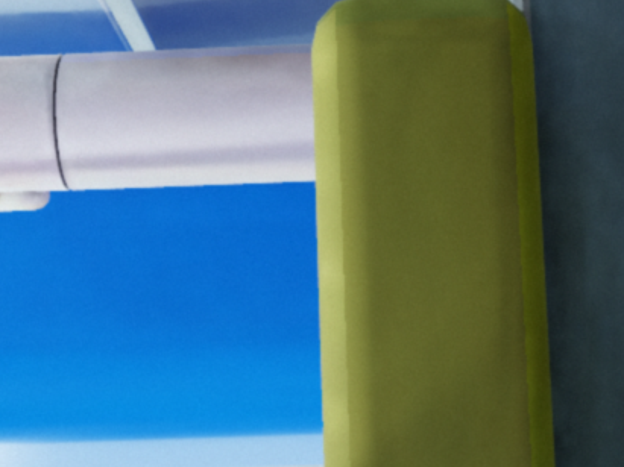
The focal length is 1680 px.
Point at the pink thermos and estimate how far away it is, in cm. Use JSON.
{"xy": [141, 134], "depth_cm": 71.7}
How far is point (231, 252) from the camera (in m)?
0.839
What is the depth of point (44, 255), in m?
0.844
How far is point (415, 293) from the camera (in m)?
0.156
